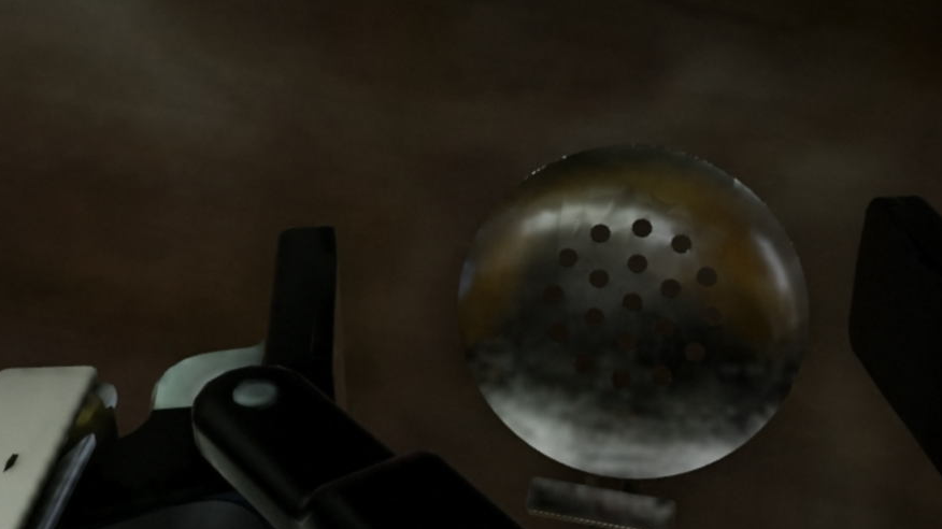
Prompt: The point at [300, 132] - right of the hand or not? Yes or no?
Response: no

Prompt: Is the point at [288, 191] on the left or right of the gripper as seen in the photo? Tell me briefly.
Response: Going by the photo, left.

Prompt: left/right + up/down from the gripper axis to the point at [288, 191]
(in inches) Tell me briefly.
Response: Go 1.7 inches to the left and 0.6 inches down.

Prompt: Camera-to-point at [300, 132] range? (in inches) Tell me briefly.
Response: The depth is 8.8 inches.

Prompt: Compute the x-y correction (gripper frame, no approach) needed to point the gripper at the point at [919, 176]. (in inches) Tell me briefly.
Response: Move 2.8 inches to the right and 0.6 inches down.

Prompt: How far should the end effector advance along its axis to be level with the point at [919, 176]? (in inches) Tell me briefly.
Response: 2.1 inches ahead.

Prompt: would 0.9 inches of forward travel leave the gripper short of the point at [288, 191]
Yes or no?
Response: yes

